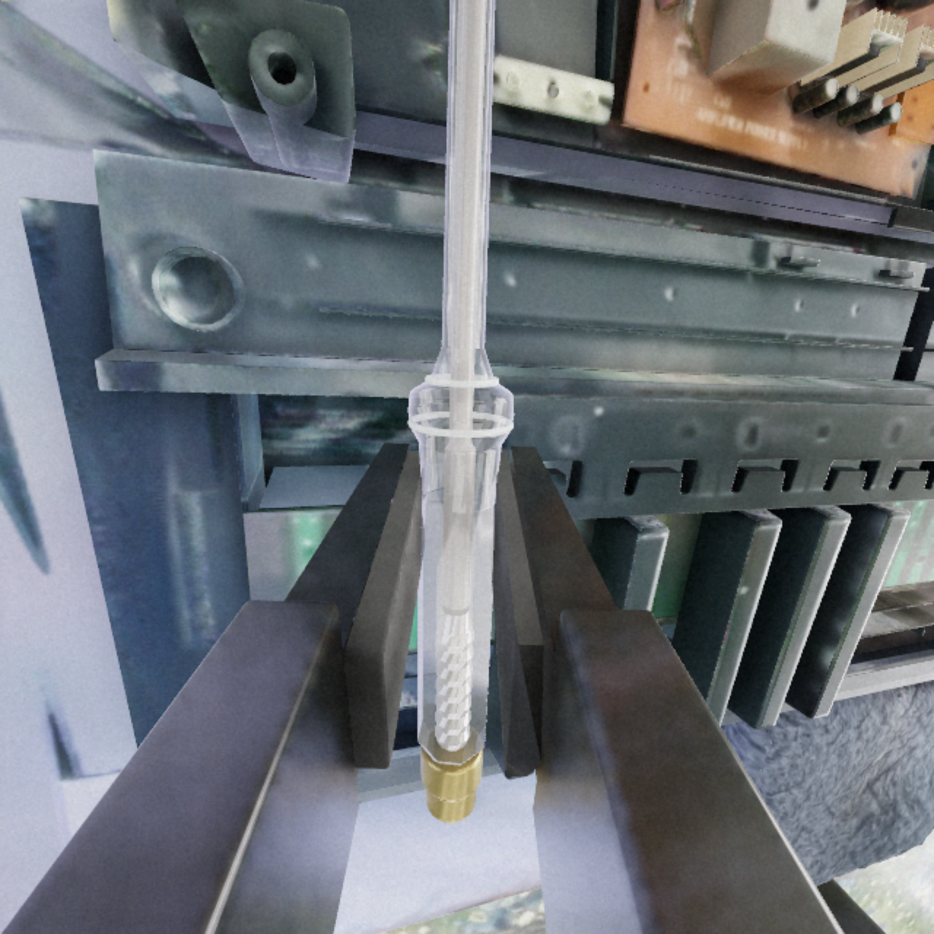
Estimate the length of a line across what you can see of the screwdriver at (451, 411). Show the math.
True size ~ 1.4 cm
Opposite edges: (408, 411), (513, 411)
Size in the image = 513 - 408 = 105 px
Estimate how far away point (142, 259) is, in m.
0.105
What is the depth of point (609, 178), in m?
0.176
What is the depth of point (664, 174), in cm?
16.8
